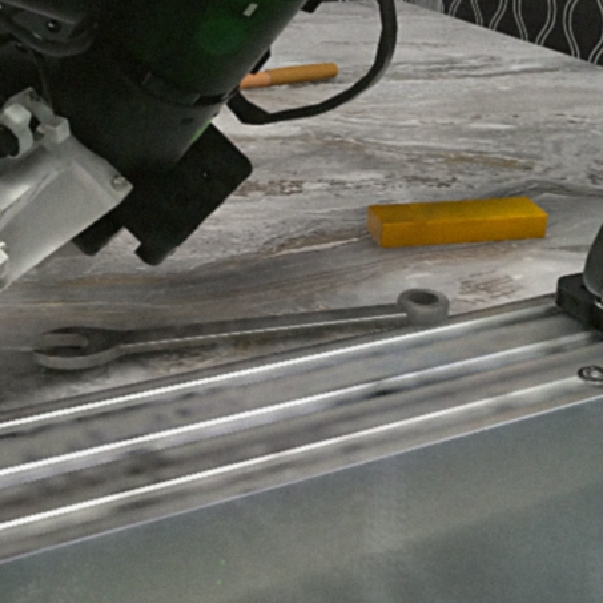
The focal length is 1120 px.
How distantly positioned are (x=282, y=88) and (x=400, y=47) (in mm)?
187

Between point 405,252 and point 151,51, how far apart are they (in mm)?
234

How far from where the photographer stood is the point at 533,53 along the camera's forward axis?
98.8 centimetres

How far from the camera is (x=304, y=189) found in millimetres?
644

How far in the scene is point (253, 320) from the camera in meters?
0.475

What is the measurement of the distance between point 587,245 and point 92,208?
0.939ft

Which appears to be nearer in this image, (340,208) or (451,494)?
(451,494)

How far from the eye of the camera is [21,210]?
0.389 m

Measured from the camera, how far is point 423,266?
54.7 cm

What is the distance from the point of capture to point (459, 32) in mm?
1063

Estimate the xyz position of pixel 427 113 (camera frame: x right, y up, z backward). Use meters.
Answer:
(0.090, 0.133, -0.798)

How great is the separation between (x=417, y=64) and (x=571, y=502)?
63.3 cm

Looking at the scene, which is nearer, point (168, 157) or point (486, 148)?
point (168, 157)

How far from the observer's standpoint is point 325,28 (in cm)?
106.2

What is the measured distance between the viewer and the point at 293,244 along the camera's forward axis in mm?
569

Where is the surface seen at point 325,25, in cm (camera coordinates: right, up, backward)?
(2.3, 26.2, -107.3)

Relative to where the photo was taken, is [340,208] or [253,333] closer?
[253,333]
